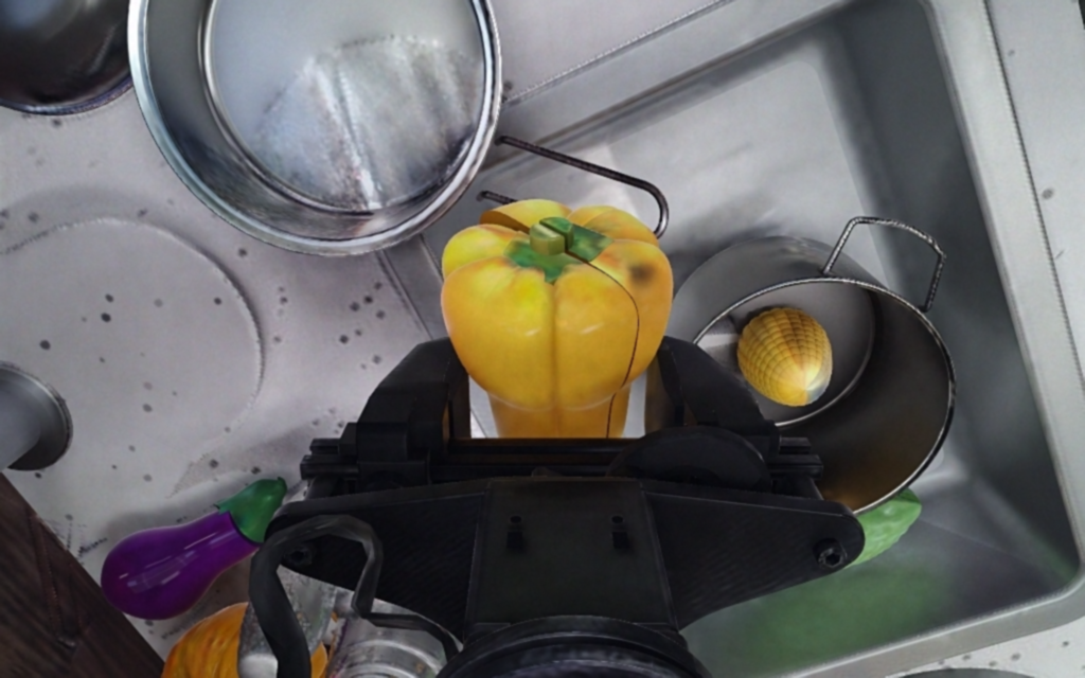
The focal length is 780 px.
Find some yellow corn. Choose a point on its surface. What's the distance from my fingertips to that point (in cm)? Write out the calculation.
Where the fingertips would meet: pixel (557, 377), depth ≈ 19.5 cm
Yellow corn: pixel (779, 370), depth ≈ 29.2 cm
Ahead = object depth − fingertip depth = 29.2 − 19.5 = 9.7 cm
Right of the fingertips ≈ 8.5 cm
Down from the fingertips ≈ 0.2 cm
Straight-line distance = √(ahead² + right² + down²) = √(9.7² + 8.5² + 0.2²) = 12.9 cm
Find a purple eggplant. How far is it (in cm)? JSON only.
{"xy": [147, 563], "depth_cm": 27.6}
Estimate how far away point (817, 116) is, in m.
0.293
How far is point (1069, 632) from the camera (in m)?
0.298
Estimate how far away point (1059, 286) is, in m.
0.243
